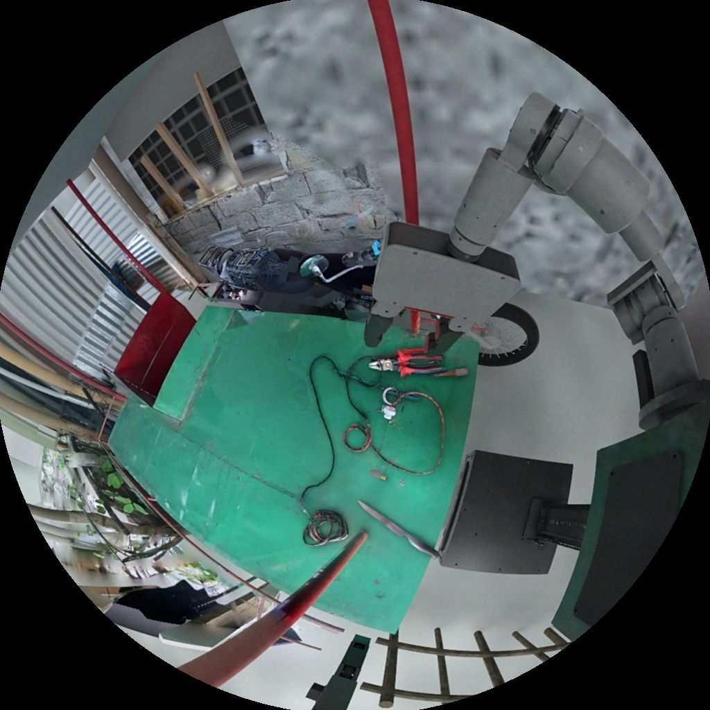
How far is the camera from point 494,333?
1.199 m

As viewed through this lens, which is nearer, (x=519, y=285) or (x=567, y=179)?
(x=567, y=179)

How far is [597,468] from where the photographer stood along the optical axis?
0.791 feet

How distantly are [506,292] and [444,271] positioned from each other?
0.089m

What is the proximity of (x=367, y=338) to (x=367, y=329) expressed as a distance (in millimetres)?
43

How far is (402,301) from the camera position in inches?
13.13

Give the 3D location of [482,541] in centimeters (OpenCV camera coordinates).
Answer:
(50.6, 73.6, 69.6)

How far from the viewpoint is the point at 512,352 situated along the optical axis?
4.219ft

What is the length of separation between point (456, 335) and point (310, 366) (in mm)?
519

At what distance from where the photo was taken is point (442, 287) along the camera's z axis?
287 mm

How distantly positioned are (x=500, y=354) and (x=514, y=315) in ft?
1.505

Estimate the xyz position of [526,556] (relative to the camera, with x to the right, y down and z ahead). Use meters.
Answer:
(0.701, 0.822, 0.599)

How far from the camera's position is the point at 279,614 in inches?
5.42

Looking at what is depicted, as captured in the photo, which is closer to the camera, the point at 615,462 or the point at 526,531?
the point at 615,462

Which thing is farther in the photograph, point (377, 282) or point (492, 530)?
point (492, 530)

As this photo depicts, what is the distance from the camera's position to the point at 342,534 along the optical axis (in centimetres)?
52.9

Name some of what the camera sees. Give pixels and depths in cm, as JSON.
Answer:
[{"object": "red cable", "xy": [370, 431], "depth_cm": 66.3}, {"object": "silver steel knife", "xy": [414, 539], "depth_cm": 48.7}, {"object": "reddish pole", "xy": [273, 623], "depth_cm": 12.1}]

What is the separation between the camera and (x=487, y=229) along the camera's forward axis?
0.186 m
